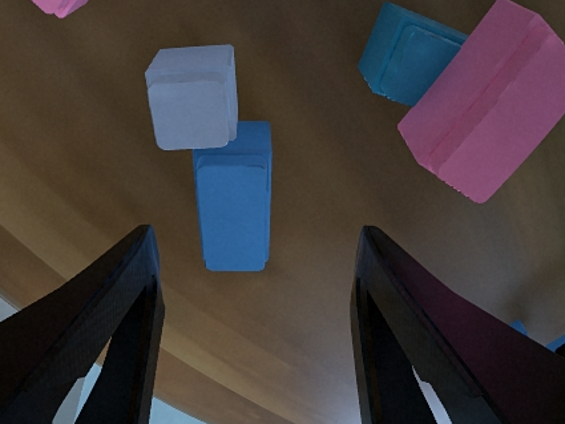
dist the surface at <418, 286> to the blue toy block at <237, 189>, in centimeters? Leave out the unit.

5.2

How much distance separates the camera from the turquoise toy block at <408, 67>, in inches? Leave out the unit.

3.5

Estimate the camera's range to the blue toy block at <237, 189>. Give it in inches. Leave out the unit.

4.2

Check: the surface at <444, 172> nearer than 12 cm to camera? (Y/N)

Y

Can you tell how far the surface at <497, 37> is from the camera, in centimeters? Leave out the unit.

7.6

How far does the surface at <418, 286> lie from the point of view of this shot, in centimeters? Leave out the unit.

7.3

